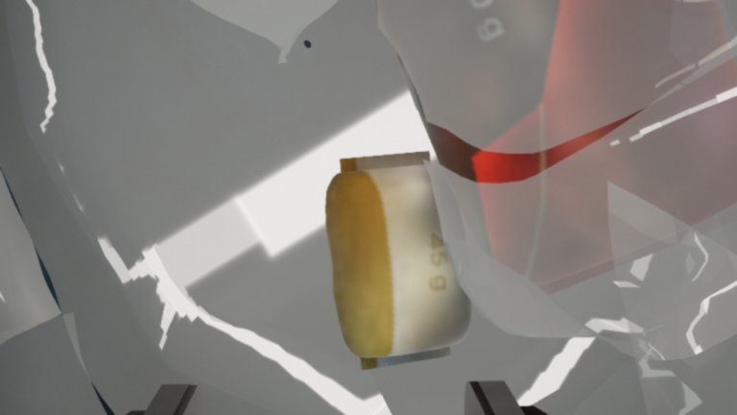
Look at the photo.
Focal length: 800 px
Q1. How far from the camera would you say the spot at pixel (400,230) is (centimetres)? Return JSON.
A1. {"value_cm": 21}

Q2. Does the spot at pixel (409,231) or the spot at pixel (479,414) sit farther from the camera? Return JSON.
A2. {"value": "spot at pixel (409,231)"}

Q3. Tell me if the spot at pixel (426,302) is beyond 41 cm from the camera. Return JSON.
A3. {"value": false}

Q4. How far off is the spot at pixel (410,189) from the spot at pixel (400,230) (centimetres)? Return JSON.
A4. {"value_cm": 1}

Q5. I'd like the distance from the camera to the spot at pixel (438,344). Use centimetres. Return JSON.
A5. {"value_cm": 22}

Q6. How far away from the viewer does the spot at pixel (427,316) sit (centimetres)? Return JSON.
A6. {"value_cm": 21}

